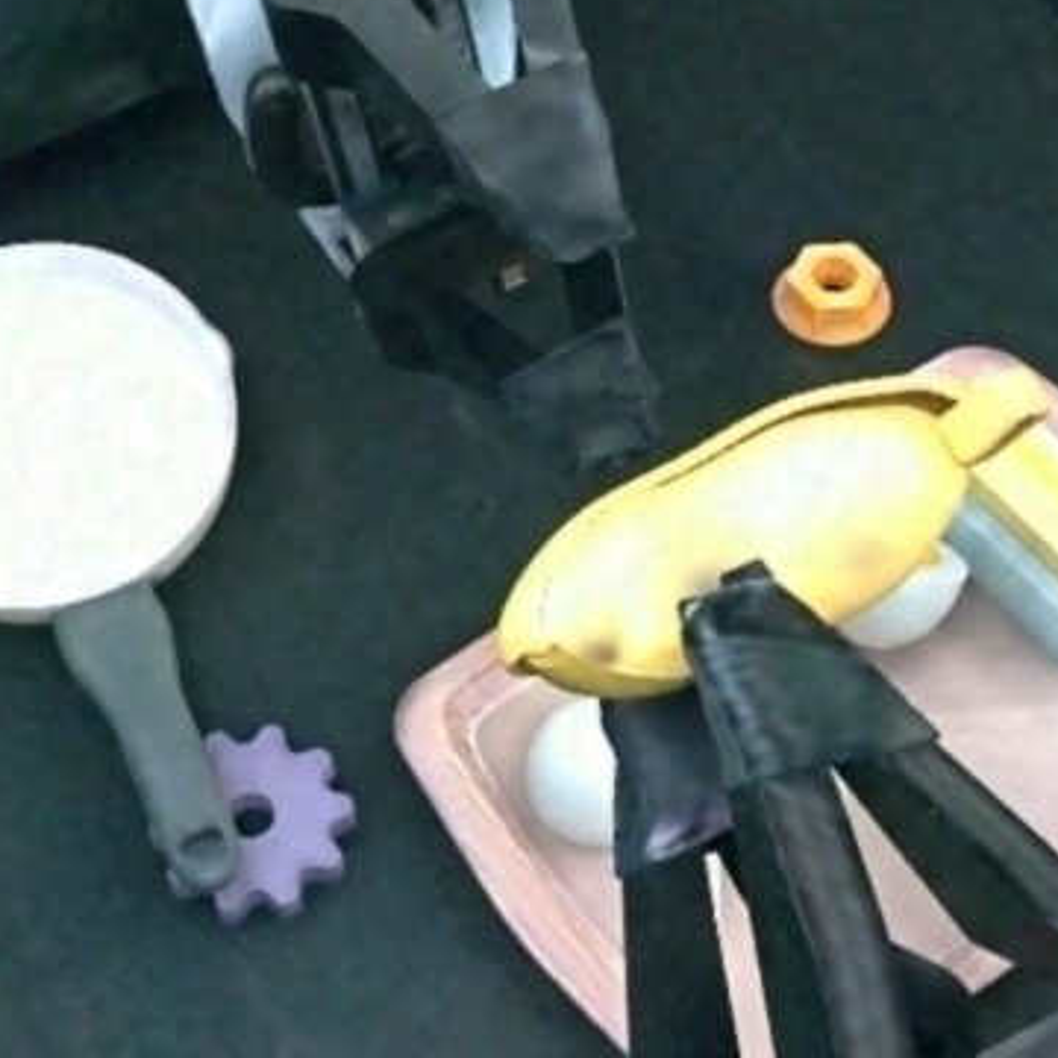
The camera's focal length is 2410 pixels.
What distance is there between the white pan at pixel column 13, row 430 and the orange toy nut at pixel column 792, row 304, in cm?

~23.6 cm.

Can you estimate how wide the orange toy nut actually is, in cm?

~3.4 cm.

How far is the banana at pixel column 627, row 577 from where the picture was taken, in cm?

~34.5 cm.

How far does the purple toy gear lie from the point of view of this shot, in cm?

~62.4 cm.

